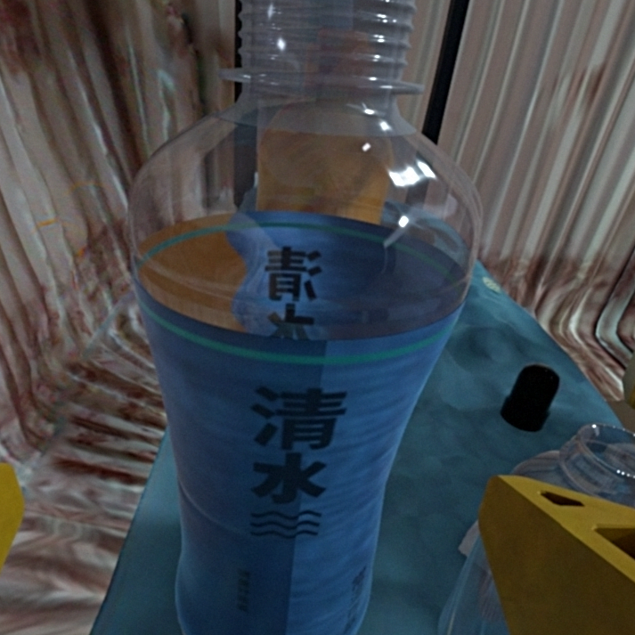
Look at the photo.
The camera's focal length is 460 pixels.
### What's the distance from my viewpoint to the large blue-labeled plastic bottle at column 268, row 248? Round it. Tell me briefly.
3 inches from the camera.

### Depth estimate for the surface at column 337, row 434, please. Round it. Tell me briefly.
About 4 inches from the camera.

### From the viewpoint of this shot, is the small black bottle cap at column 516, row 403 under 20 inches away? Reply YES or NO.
YES

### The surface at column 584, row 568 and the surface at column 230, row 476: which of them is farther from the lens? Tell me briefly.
The surface at column 230, row 476 lies farther out.

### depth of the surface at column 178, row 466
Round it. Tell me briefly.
Its depth is about 5 inches.

